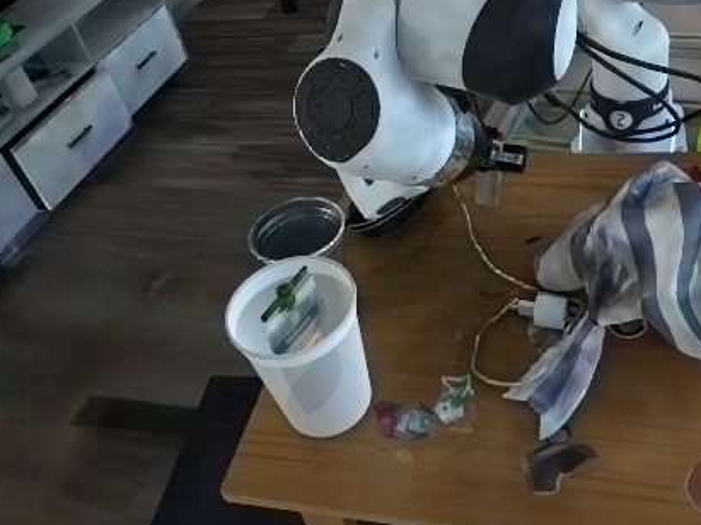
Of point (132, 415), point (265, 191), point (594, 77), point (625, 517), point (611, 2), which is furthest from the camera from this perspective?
point (265, 191)

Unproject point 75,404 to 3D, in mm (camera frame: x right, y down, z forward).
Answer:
(-755, 389, 2075)

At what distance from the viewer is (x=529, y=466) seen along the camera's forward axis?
2.036ft

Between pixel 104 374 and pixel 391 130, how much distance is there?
1.84 meters

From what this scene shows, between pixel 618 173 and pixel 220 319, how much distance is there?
1529 mm

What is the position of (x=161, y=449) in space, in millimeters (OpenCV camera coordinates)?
(-477, 470, 1899)

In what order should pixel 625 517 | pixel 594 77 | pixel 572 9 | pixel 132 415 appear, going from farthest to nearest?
1. pixel 132 415
2. pixel 594 77
3. pixel 625 517
4. pixel 572 9

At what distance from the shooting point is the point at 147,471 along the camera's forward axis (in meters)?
1.86

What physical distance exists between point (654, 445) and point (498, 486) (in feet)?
0.45

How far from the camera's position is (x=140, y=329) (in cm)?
223.1

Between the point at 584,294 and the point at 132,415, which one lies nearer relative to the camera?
the point at 584,294

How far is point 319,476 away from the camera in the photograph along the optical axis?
26.09 inches

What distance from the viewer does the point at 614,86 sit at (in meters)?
1.03

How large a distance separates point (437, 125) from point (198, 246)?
200.0cm

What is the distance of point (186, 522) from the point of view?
1276 millimetres

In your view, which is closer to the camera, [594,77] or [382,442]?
[382,442]

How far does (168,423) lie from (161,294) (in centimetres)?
50.8

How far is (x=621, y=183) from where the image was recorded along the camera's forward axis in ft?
2.77

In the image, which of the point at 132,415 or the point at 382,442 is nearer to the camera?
the point at 382,442

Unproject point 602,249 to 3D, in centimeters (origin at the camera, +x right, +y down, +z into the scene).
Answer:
(22.9, -1.1, 64.0)

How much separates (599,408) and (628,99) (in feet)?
1.89

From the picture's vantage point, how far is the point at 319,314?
674mm

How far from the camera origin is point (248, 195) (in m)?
2.61
